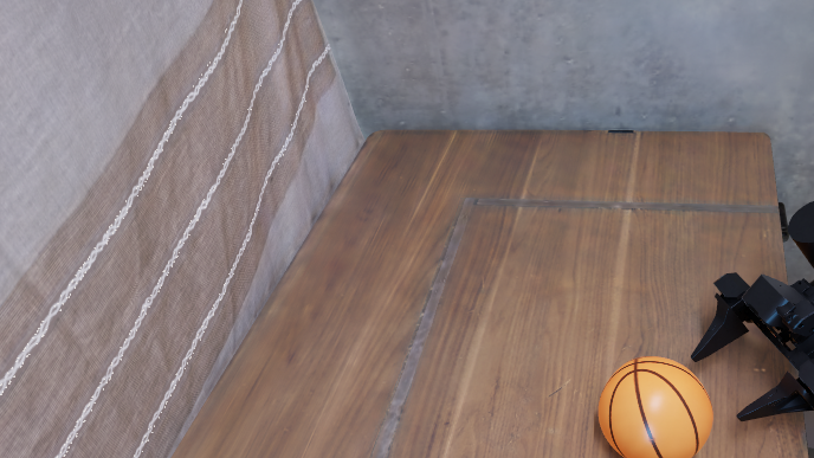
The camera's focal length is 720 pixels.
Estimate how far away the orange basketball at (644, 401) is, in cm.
71.4
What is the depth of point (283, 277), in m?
1.14
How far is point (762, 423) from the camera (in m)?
0.81
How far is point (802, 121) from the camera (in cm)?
121.4
